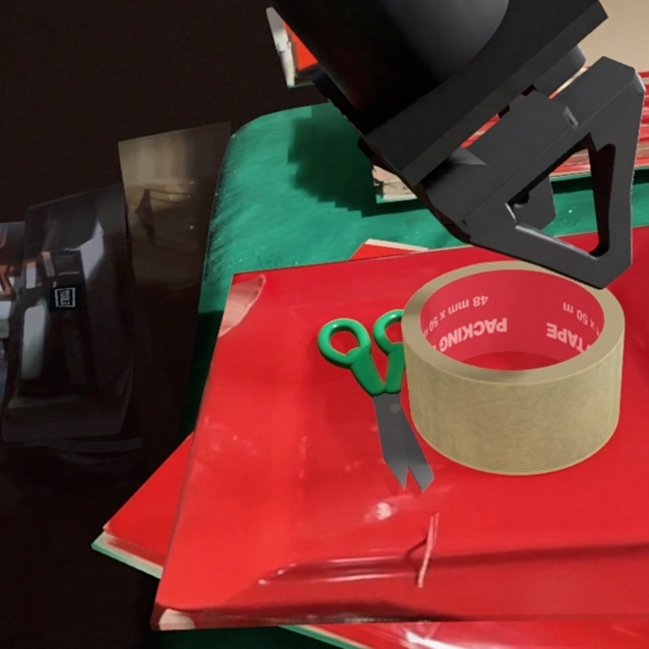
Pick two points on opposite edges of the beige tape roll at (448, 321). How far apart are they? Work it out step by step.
True size ≈ 8.5 cm
Edges: (406, 368), (621, 368)
Apparent size = 621 − 406 = 215 px
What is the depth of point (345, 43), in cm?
22.0
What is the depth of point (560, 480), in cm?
32.0
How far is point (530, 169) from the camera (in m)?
0.22
